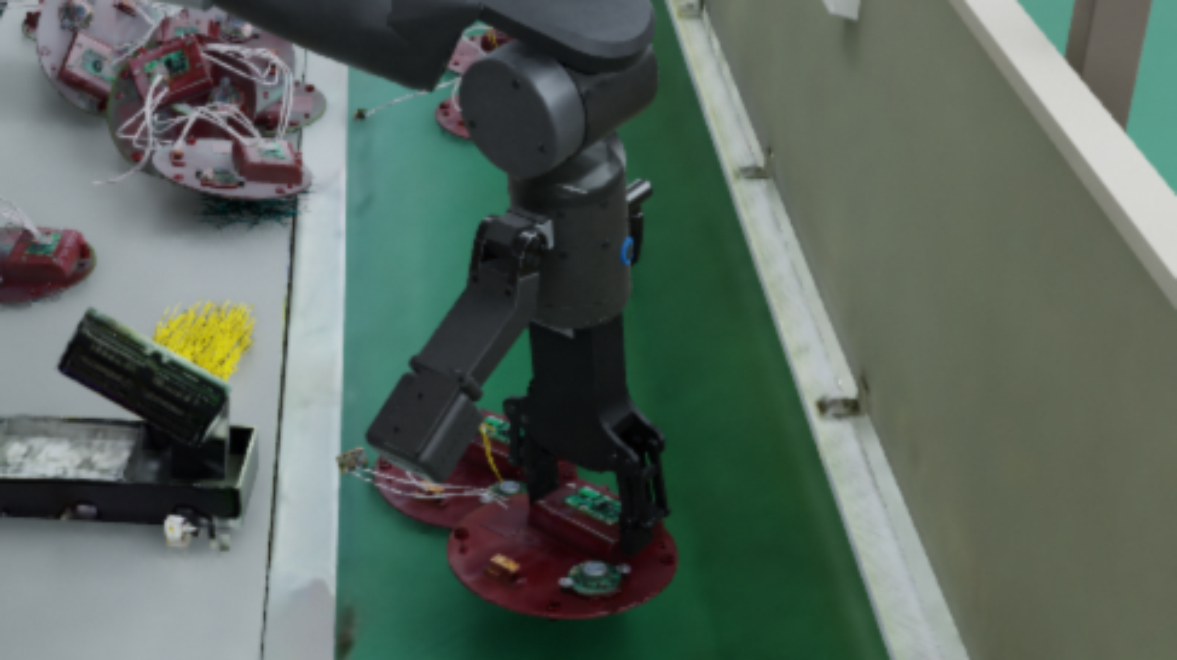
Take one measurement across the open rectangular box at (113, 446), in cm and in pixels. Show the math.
Physical span ≈ 12.0 cm
Opposite edges: (109, 521), (120, 321)
Span in pixels = √((120 - 109)² + (521 - 321)²) = 200 px
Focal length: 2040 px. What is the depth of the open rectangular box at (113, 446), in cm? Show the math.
Distance from the camera = focal length × physical span / span in pixels = 2040 × 12.0 / 200 = 122.4 cm
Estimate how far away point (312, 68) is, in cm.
186.6
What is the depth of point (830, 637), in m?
1.131
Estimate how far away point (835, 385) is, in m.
1.357
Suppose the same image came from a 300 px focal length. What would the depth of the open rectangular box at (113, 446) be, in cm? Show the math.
Distance from the camera = focal length × physical span / span in pixels = 300 × 12.0 / 200 = 18.0 cm
